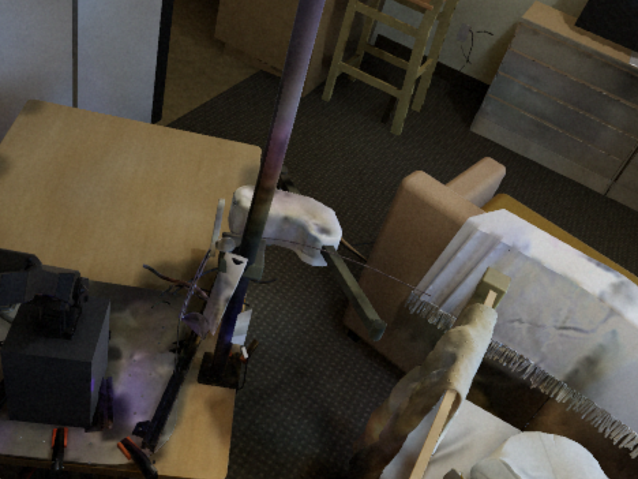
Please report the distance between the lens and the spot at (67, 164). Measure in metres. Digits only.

1.68

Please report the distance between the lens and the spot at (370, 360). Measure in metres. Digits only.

2.44

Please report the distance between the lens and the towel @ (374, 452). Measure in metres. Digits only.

1.42

